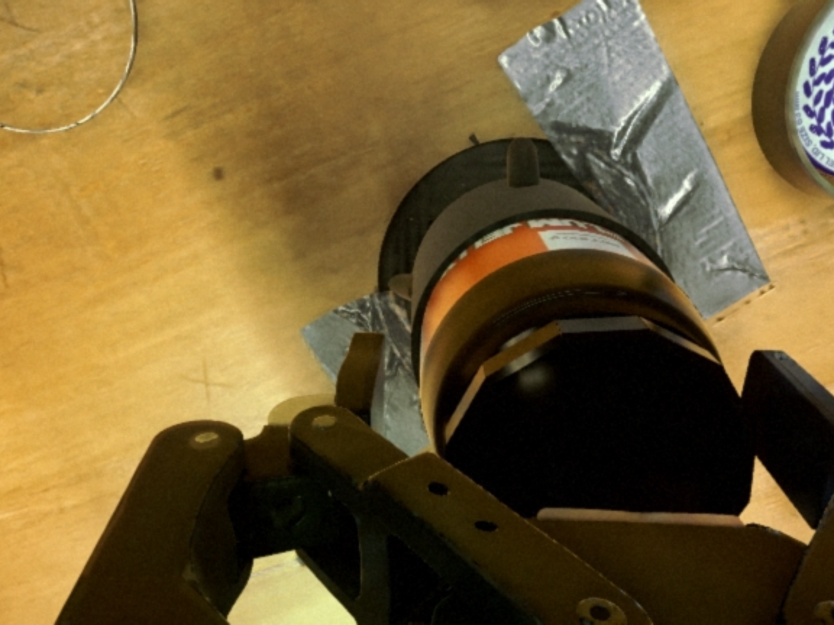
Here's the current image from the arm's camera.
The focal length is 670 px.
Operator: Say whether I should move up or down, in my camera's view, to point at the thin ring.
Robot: Up.
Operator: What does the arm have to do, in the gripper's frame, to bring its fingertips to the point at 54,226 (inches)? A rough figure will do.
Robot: Left: 7 inches, then up: 0 inches, then forward: 3 inches.
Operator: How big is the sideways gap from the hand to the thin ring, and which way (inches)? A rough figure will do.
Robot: Left: 5 inches.
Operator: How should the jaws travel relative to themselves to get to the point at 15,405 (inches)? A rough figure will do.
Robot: Left: 8 inches, then down: 2 inches, then forward: 3 inches.
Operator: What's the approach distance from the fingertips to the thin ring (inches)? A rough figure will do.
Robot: 3 inches.
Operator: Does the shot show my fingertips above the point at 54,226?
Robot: No.
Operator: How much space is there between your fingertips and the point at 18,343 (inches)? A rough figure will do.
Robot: 8 inches.
